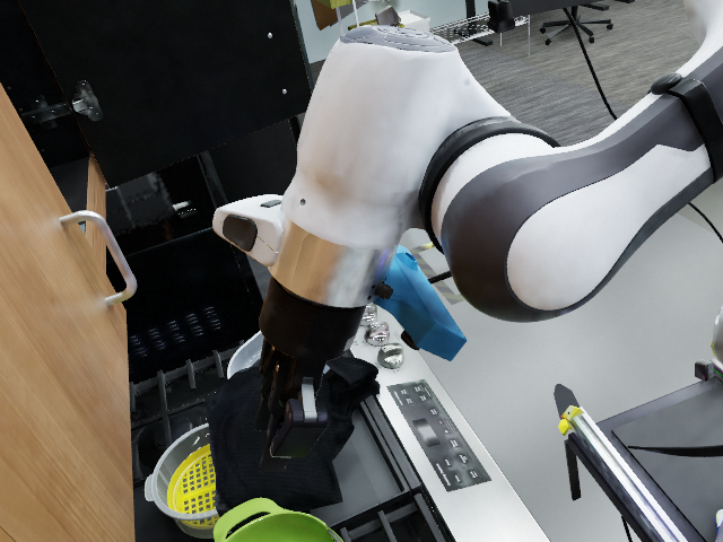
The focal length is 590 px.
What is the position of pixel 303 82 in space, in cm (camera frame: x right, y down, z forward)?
(-10.3, -33.5, 105.0)

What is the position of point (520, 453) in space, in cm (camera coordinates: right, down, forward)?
(54.0, 62.0, 198.9)

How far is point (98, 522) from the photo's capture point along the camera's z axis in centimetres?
38.1

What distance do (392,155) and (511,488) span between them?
0.726m

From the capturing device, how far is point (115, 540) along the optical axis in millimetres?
397

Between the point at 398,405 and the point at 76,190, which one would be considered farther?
the point at 398,405

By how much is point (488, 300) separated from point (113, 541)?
29.3cm

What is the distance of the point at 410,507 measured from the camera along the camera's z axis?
0.874 metres

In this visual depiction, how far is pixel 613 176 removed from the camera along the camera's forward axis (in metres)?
0.305

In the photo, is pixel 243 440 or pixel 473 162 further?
pixel 243 440

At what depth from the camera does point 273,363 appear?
48.2cm

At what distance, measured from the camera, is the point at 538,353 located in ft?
7.645

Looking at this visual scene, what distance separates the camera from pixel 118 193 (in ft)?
4.601

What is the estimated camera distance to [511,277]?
0.310 meters

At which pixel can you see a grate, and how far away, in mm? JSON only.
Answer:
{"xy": [186, 370], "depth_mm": 1199}

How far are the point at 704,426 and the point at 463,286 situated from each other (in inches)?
27.87

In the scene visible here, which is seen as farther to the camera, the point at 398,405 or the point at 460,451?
the point at 398,405

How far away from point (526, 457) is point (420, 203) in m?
1.796
